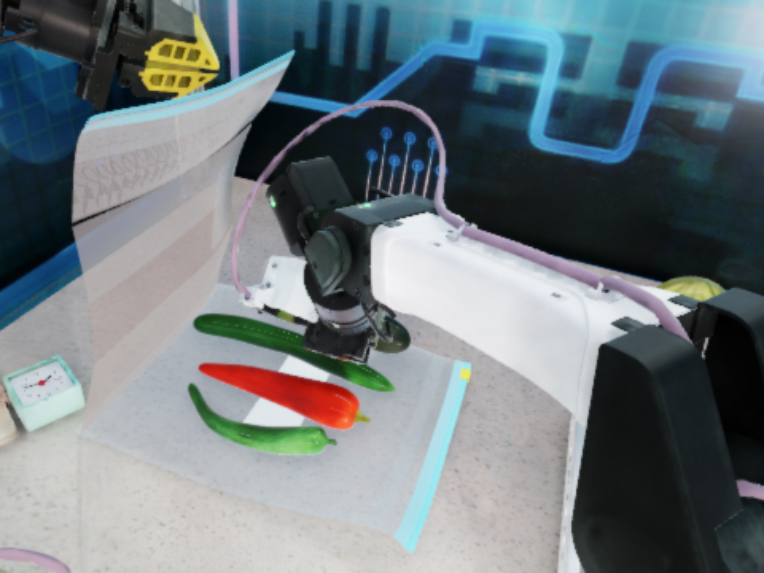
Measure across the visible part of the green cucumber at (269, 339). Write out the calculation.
Physical span: about 21.9 cm
Opposite edges: (199, 316), (388, 379)
Span in pixels = sqrt((388 - 199)^2 + (379 - 316)^2) = 199 px
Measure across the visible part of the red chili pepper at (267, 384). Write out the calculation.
Physical span: about 18.9 cm
Opposite edges: (202, 362), (370, 419)
Span in pixels = sqrt((370 - 202)^2 + (419 - 362)^2) = 177 px
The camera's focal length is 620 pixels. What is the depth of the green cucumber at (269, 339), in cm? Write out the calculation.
Distance = focal length * physical span / span in pixels = 620 * 21.9 / 199 = 68.2 cm
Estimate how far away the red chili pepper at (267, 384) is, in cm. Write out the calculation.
Distance = focal length * physical span / span in pixels = 620 * 18.9 / 177 = 66.2 cm
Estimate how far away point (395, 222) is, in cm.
39.4
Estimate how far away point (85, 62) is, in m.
0.449
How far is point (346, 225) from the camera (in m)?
0.415
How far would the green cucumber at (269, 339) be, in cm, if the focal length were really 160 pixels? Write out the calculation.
Distance = focal length * physical span / span in pixels = 160 * 21.9 / 199 = 17.6 cm
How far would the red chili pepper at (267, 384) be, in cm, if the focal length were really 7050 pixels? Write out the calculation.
Distance = focal length * physical span / span in pixels = 7050 * 18.9 / 177 = 752.8 cm
